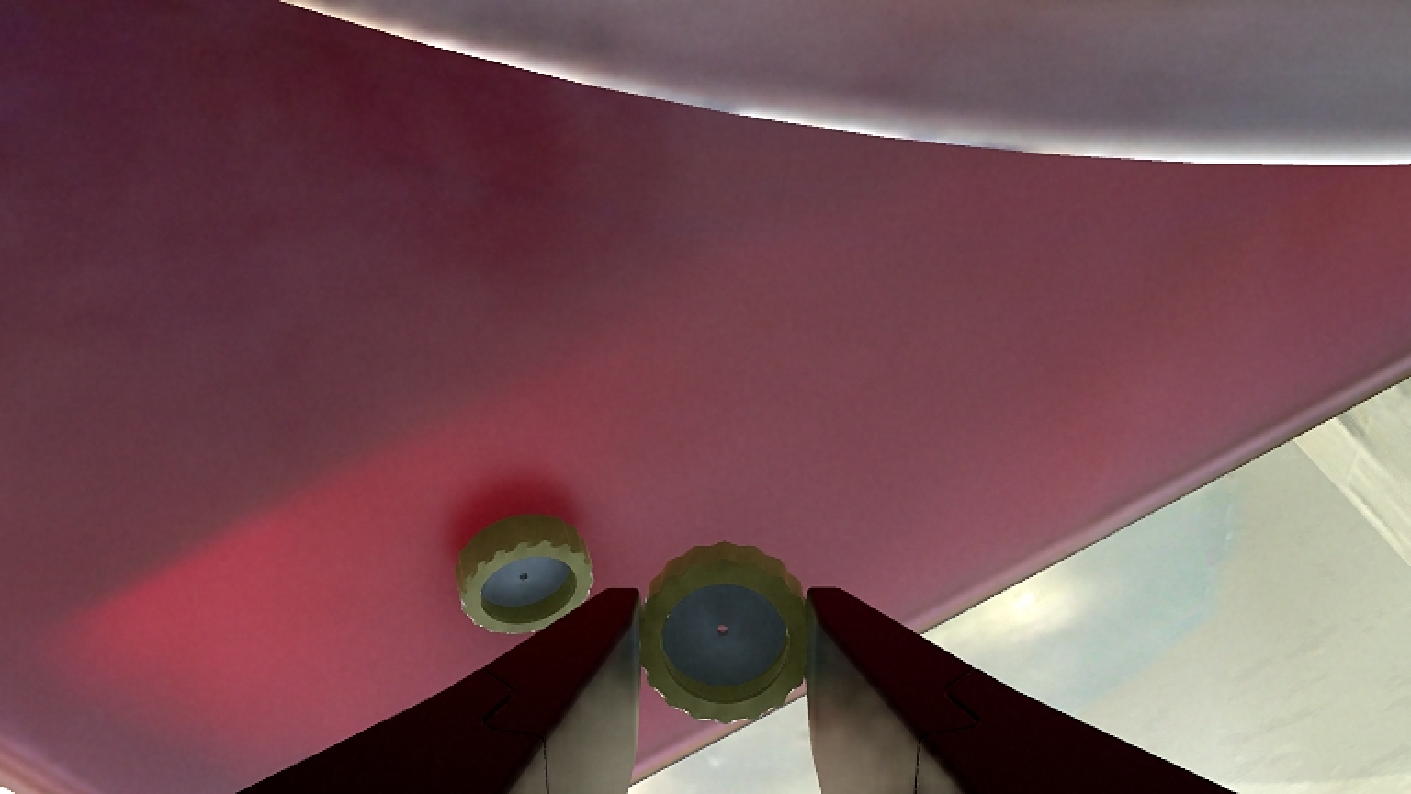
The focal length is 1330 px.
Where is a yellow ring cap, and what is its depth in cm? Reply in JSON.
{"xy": [702, 559], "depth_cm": 15.3}
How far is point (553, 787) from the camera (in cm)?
10.7
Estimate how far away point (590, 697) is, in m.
0.120
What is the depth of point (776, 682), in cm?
15.5
